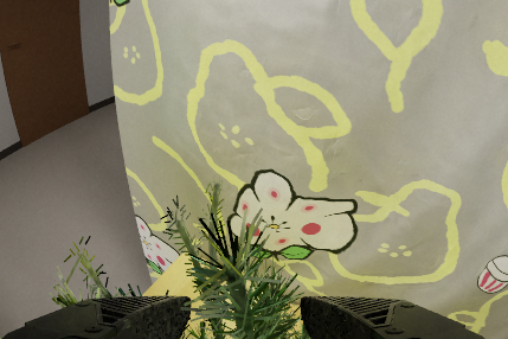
### what correction lines the end effector up with the spot at pixel x=194, y=262? horizontal and vertical
3.0 centimetres left / 2.1 centimetres up

### What is the forward (approach-axis) distance from the jaw tips to the spot at pixel x=194, y=262?
2.5 centimetres

